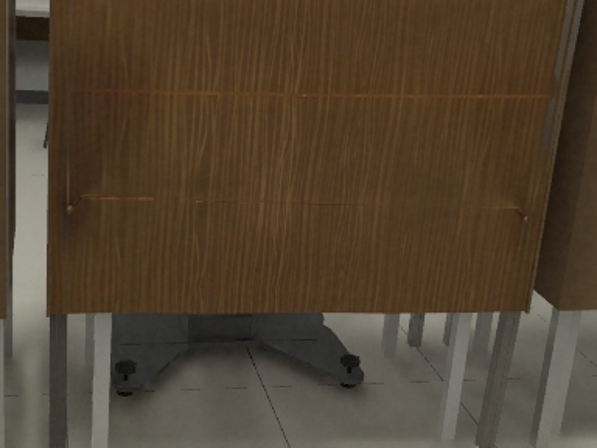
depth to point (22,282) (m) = 3.8
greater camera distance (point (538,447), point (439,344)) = point (439,344)
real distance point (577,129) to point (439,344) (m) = 1.1
